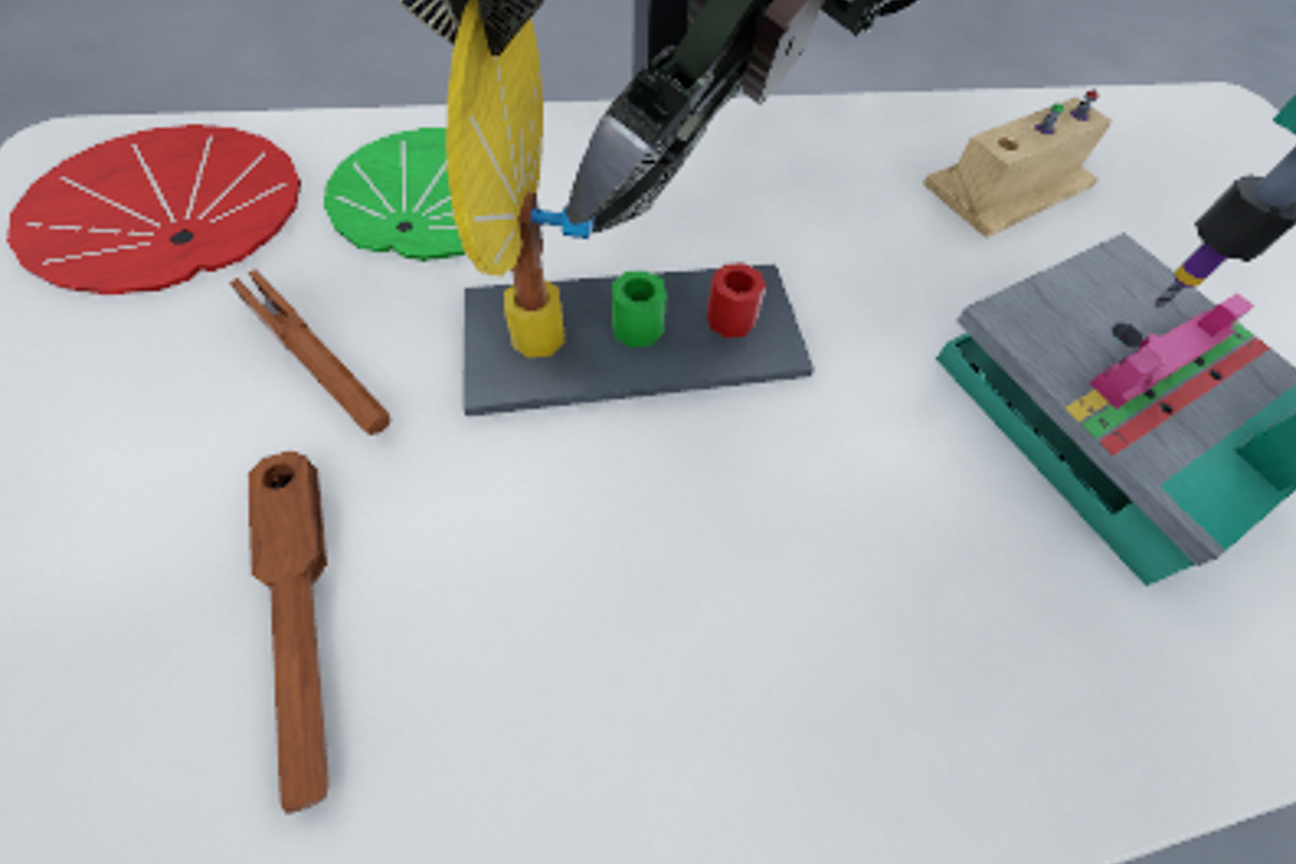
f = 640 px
Prompt: Does the stand @ x=505, y=355 stretch wider than 6 centimetres?
Response: Yes.

Prompt: Say how far the stand @ x=505, y=355 is from the green drilling stand @ x=1235, y=443. Use cm. Just the number.
Response: 42.8

Prompt: What's your best estimate of how long the stand @ x=505, y=355 is? Use cm. Just the number.
Response: 21.7

Prompt: Okay, the handle @ x=296, y=564 versus the red disc @ x=67, y=227: which one's closer to the camera?
Response: handle

Prompt: what is distance of the bit block @ x=1022, y=188 to the camera
Use cm. Just the number.
Response: 54.4

Prompt: Depth reading at the yellow disc @ x=499, y=139? Use cm. Just the number.
Response: 27.5

